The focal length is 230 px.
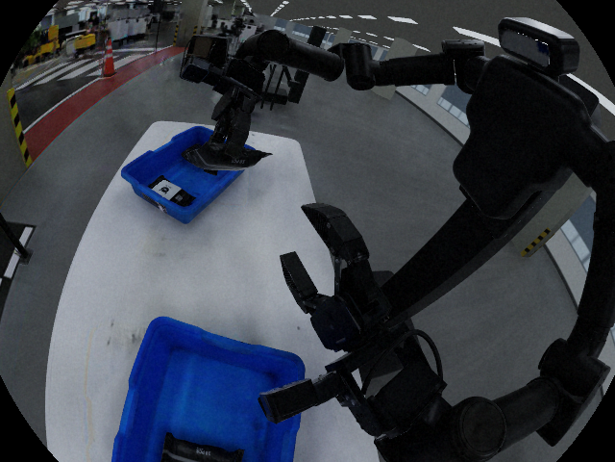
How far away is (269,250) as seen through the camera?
521 mm

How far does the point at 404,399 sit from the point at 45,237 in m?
1.936

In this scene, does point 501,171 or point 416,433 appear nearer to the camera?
point 416,433

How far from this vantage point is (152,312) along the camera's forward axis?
0.338 metres

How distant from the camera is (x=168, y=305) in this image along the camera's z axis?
36.0 centimetres

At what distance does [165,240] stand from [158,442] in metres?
0.395

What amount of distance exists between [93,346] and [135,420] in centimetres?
16.1

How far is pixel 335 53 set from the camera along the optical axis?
1.587ft

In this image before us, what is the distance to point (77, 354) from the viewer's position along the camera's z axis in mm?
221

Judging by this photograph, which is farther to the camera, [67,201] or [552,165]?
[67,201]

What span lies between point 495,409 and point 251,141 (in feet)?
3.065

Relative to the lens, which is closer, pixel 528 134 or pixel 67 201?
pixel 528 134

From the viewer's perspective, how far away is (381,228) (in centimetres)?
201.9

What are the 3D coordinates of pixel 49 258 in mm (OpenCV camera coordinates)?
(-1574, 167, 787)

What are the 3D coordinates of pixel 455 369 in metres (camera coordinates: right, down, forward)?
(1.084, 1.013, 1.268)

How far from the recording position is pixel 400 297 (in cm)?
80.2

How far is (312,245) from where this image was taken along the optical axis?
57.5 cm
